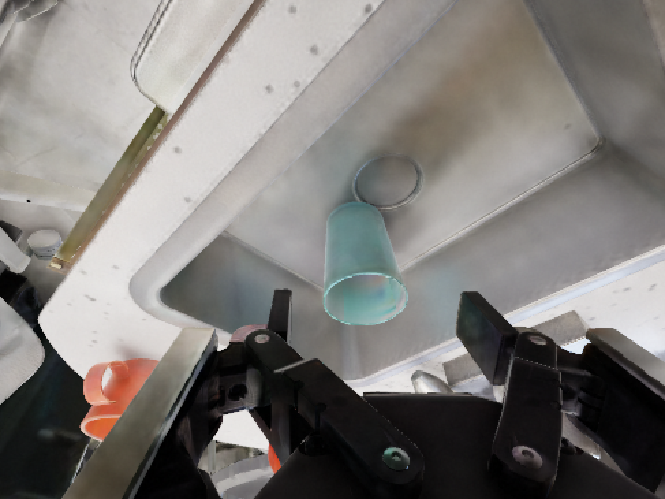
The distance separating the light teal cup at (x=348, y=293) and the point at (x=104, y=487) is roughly 18.2 cm.
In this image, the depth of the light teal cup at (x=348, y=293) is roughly 23.5 cm.
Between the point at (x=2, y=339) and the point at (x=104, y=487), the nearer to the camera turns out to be the point at (x=104, y=487).
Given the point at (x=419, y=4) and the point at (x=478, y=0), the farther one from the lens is the point at (x=478, y=0).
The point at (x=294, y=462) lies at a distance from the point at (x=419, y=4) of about 11.9 cm.
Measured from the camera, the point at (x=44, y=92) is 65.9 cm away.
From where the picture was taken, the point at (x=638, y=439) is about 9.6 cm away.
